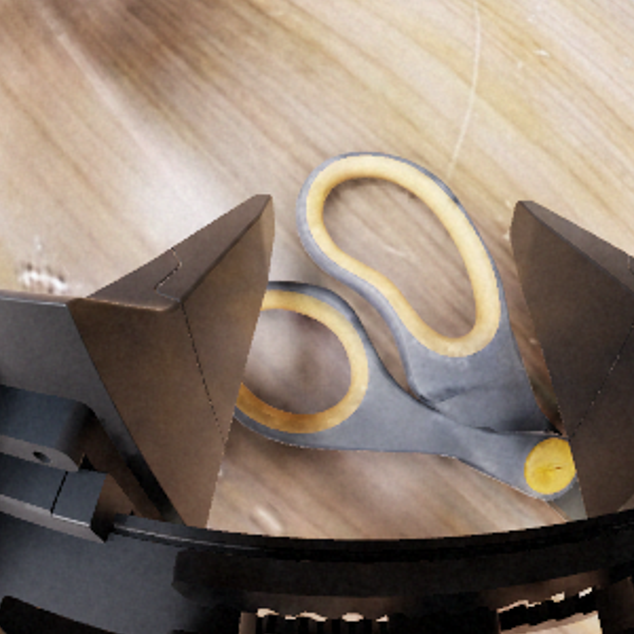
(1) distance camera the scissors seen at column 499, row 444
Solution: Approximately 0.120 m.
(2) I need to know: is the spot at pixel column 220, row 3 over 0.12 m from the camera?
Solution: Yep.
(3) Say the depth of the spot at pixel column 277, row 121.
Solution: Approximately 0.143 m.
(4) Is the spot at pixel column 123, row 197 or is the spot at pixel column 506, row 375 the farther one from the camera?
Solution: The spot at pixel column 123, row 197.
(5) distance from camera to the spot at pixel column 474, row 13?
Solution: Approximately 0.141 m.
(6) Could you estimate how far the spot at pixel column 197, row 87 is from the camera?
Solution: Approximately 0.146 m.
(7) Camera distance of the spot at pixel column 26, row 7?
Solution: Approximately 0.155 m.
